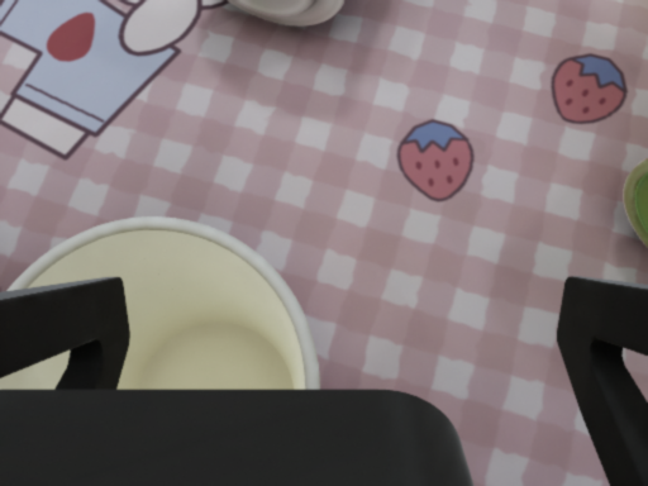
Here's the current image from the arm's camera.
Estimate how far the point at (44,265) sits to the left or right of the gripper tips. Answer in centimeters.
Left 6.4 centimeters.
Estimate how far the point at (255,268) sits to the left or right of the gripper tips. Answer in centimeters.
Left 1.9 centimeters.
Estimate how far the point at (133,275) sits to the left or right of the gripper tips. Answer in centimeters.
Left 5.3 centimeters.
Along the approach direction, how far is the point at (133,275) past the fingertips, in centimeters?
Approximately 3.6 centimeters.
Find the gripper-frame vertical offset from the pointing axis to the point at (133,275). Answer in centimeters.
Down 1.0 centimeters.
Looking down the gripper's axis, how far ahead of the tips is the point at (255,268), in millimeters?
Approximately 13 millimeters.
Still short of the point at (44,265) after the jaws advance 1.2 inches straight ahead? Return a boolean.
False
